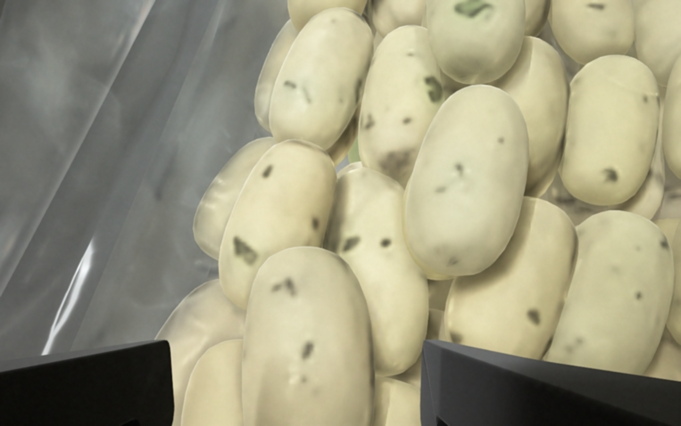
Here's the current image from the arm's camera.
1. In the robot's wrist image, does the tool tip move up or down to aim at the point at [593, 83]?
up
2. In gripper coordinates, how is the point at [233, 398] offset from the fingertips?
left 0.020 m; down 0.030 m; forward 0.044 m
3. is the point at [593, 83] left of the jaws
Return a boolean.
false
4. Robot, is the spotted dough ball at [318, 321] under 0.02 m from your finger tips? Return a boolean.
false
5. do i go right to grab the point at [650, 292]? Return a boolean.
true
